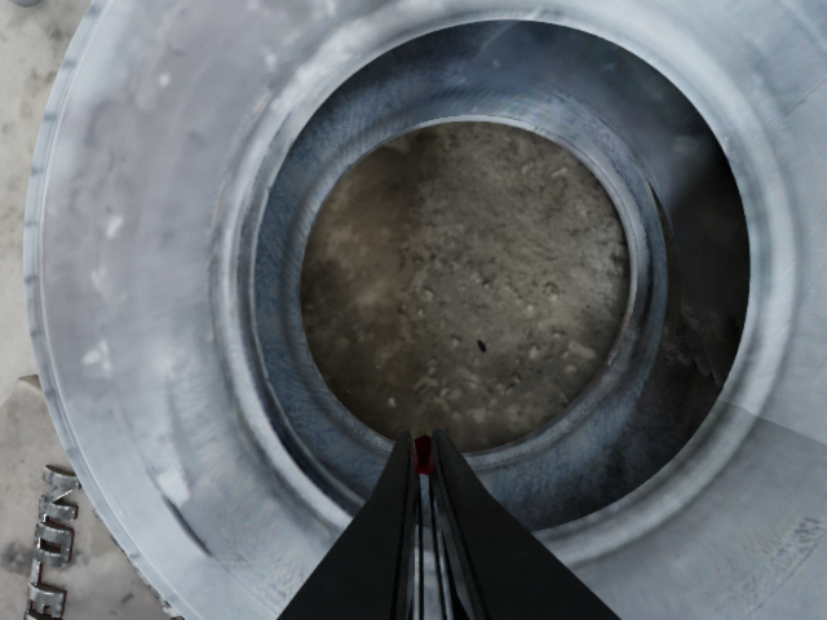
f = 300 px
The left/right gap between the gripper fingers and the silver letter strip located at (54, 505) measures 348 millimeters to the left.
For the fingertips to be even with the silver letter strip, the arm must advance 145 millimeters.
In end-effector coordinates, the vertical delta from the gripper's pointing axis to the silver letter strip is 208 millimeters down.
